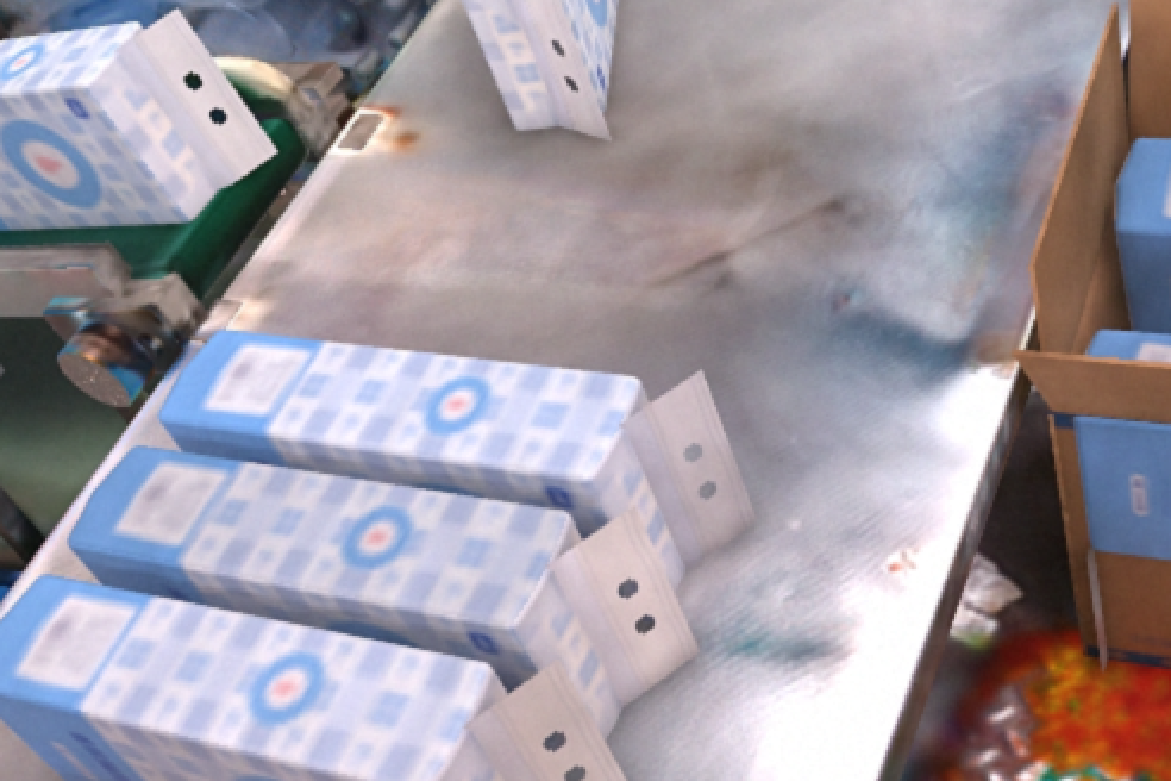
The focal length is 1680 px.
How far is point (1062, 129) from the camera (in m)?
1.367
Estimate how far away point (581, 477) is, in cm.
102.9
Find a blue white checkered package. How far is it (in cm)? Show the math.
Position in the image: (84, 132)
Opposite edges: (43, 33), (75, 228)
Span in pixels = √((75 − 43)² + (228 − 33)²) = 198 px
Real span ≈ 18.0 cm
Distance = focal length × real span / span in pixels = 1680 × 18.0 / 198 = 152.7 cm
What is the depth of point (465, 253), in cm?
145.2
